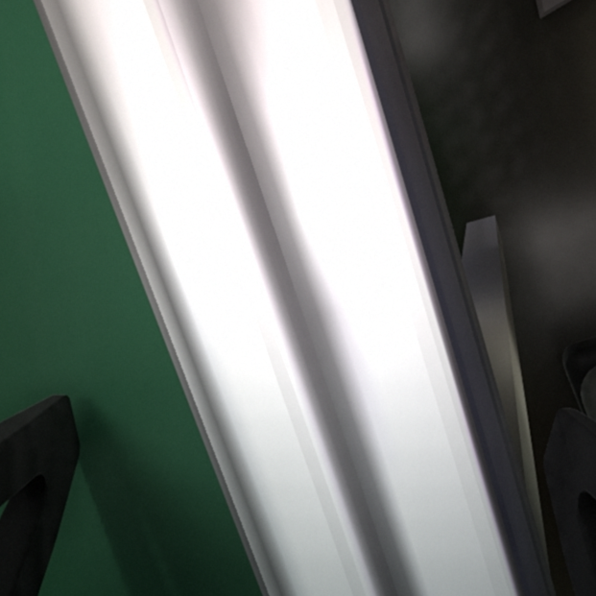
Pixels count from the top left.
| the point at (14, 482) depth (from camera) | 0.09 metres |
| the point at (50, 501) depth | 0.11 metres |
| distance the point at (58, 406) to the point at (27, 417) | 0.01 metres |
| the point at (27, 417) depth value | 0.10 metres |
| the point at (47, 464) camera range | 0.10 metres |
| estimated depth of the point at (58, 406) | 0.11 metres |
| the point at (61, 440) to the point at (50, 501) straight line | 0.01 metres |
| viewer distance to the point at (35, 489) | 0.10 metres |
